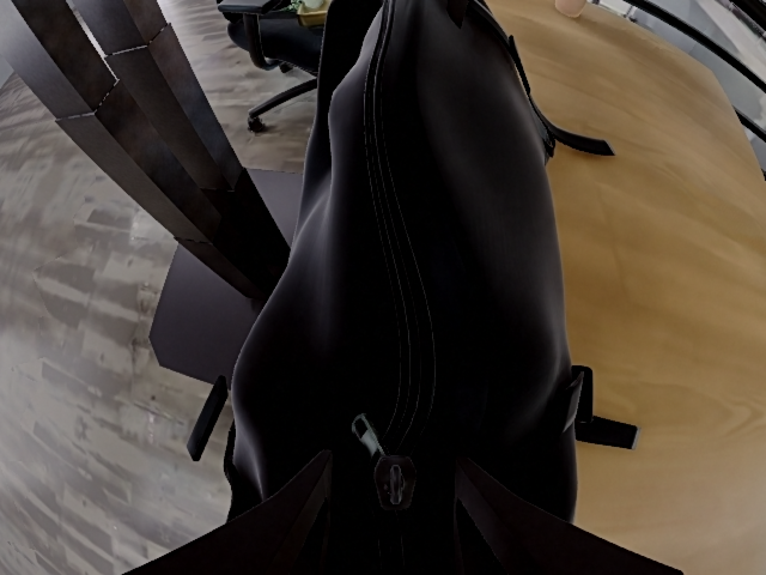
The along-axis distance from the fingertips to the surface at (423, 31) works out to 95 mm.
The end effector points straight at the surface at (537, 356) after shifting 53 mm to the right and 25 mm up.
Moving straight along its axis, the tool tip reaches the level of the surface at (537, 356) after 25 mm.
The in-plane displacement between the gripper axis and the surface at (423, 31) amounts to 18 mm to the right and 170 mm up.
